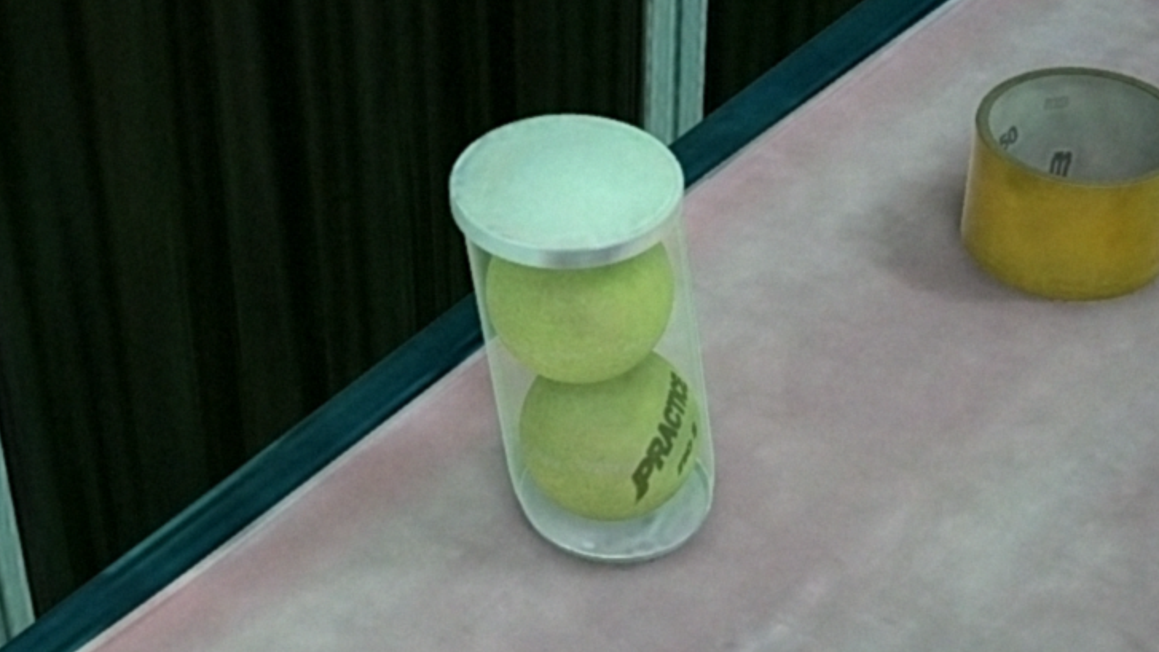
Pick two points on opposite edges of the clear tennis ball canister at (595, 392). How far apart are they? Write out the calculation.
True span ≈ 7.2 cm
Edge pixels: (497, 405), (703, 379)
Apparent span = √((703 - 497)² + (405 - 379)²) = 208 px
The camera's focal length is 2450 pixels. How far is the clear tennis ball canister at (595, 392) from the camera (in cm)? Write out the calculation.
Depth = focal length · true span / apparent span = 2450 · 7.2 / 208 = 84.8 cm
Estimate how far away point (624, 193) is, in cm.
81.8
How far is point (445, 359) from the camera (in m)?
0.972
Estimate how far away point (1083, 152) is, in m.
1.030
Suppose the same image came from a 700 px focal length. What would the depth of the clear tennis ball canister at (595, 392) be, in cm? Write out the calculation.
Depth = focal length · true span / apparent span = 700 · 7.2 / 208 = 24.2 cm
